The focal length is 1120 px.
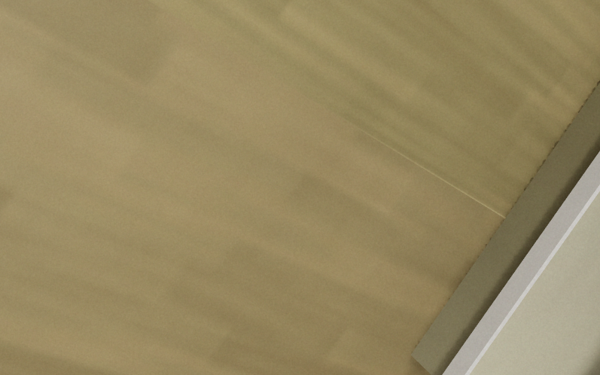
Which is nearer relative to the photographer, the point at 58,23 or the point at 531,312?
the point at 58,23

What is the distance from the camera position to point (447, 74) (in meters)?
1.66

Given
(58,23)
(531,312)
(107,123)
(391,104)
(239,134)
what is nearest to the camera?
(58,23)

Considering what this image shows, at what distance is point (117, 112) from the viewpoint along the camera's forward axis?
1.38 meters

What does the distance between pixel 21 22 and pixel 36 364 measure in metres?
0.49

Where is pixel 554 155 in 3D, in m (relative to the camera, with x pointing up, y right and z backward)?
(0.053, 0.420, -1.866)

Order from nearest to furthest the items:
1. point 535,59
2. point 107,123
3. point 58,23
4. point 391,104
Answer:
point 58,23, point 107,123, point 391,104, point 535,59

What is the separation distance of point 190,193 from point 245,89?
15.8 cm

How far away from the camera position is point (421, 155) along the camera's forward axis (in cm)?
171.2

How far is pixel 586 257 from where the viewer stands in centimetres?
187.2

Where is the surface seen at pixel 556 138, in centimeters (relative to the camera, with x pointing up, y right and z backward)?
(8.0, 42.4, -186.9)

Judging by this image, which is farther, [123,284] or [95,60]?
[123,284]

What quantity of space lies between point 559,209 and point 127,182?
0.74m

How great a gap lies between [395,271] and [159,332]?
42.2 cm

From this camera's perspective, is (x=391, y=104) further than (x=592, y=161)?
No

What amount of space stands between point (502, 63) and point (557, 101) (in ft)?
0.54

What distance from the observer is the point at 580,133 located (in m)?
1.84

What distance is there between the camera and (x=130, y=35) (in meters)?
1.33

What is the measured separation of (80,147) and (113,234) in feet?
0.48

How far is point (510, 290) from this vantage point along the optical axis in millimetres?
1833

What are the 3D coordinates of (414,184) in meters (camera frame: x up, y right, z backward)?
(0.004, 0.176, -1.735)

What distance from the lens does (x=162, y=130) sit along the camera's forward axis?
4.680ft

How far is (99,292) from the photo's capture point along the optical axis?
150.0 centimetres
